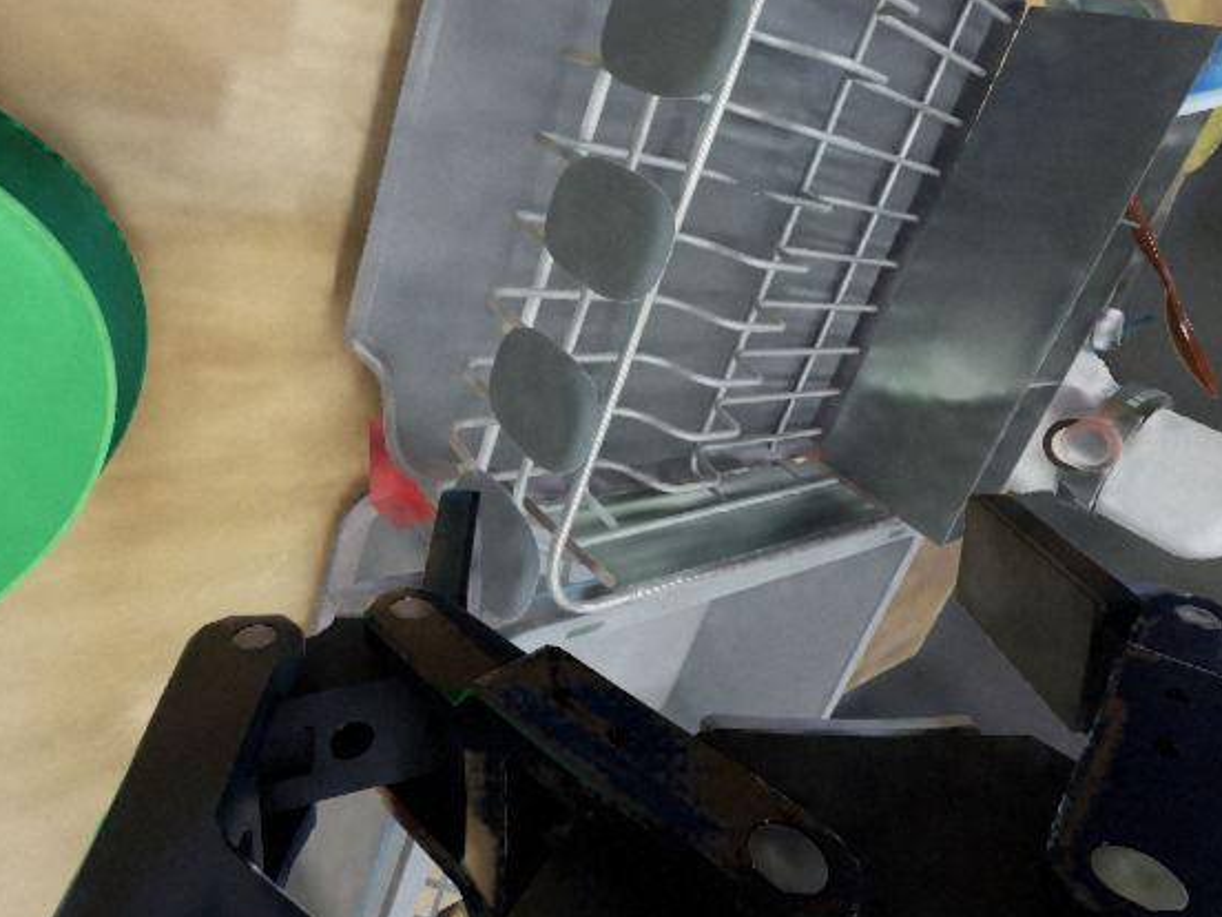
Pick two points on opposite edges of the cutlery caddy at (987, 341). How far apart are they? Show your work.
Actual size: about 29.7 cm
Opposite edges: (903, 522), (1140, 17)
Size in the image = sqrt((1140 - 903)^2 + (522 - 17)^2) = 558 px
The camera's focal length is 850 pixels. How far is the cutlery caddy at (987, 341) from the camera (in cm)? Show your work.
Depth = focal length * actual size / size in the image = 850 * 29.7 / 558 = 45.2 cm
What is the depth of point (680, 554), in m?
0.412
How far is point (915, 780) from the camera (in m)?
0.081
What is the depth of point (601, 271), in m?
0.256
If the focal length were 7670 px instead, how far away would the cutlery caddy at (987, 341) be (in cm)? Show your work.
Depth = focal length * actual size / size in the image = 7670 * 29.7 / 558 = 408.2 cm
